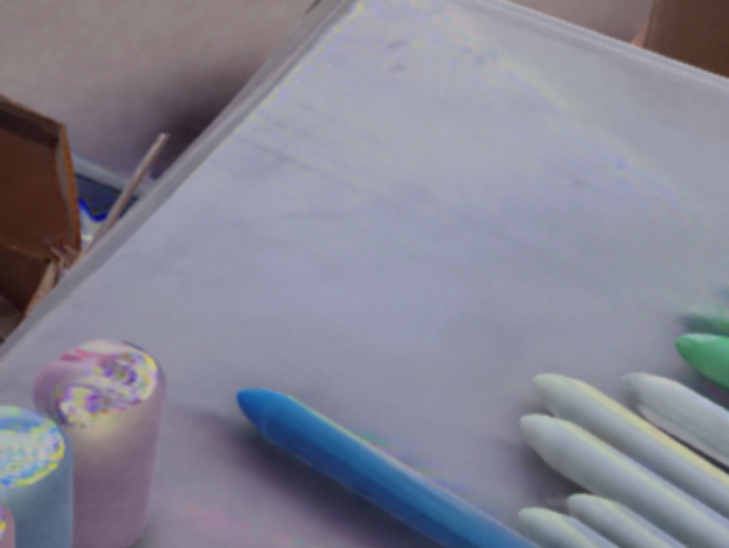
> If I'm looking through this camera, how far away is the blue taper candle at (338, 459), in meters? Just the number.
1.41
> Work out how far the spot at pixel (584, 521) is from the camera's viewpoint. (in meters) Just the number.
1.41
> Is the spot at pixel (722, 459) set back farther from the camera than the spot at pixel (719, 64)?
no
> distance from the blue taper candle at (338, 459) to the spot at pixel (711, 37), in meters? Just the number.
0.87
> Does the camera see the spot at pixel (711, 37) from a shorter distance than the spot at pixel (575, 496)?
no
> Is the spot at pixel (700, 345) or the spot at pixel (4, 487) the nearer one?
spot at pixel (4, 487)
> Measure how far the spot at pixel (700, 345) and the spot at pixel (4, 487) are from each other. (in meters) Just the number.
0.36
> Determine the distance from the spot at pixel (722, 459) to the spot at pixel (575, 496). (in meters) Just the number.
0.08
